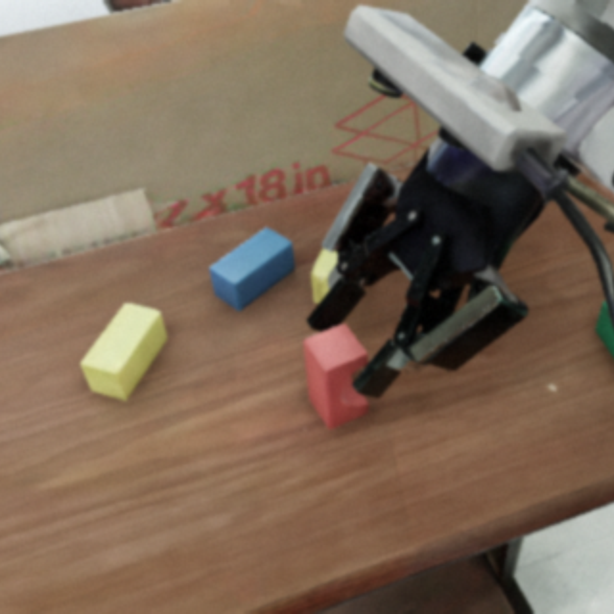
Estimate the actual length of the long yellow block near (127, 348). Give it in millimeters. Just the number. Answer: 67
Determine the length of the blue rectangular block near (229, 281). Give it in millimeters. Just the number. Answer: 68
How much distance separates the camera from the blue rectangular block near (229, 281)? Give it in millimeters. Just the number. Answer: 582
Can you tell whether the blue rectangular block near (229, 281) is broader than 20 millimeters? Yes or no? Answer: Yes.
How wide is the long yellow block near (127, 348), so I know how far to open the claw? Give it in millimeters. Just the number. Answer: 38
